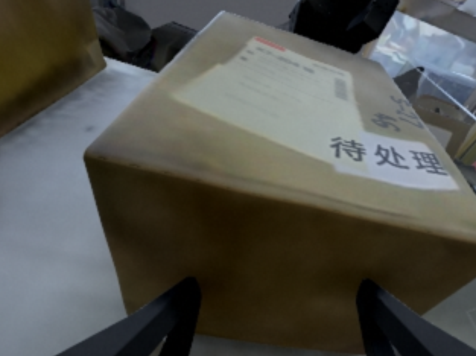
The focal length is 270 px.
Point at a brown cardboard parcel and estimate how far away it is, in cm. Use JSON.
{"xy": [324, 178], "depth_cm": 9.0}
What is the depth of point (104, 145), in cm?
7.0
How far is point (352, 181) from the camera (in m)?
0.094
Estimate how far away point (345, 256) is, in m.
0.094
